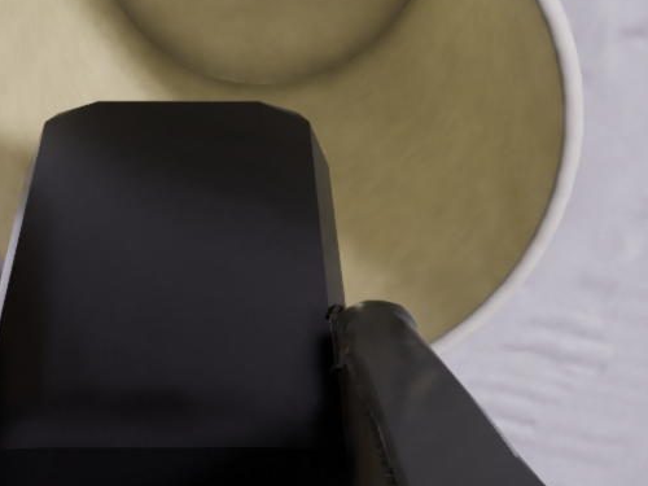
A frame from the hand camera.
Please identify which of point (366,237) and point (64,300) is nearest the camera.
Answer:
point (64,300)
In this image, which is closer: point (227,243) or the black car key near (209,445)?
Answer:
black car key near (209,445)
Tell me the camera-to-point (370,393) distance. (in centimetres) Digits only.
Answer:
10.6
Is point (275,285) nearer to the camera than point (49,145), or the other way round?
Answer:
point (275,285)
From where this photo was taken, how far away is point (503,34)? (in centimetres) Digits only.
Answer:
20.1
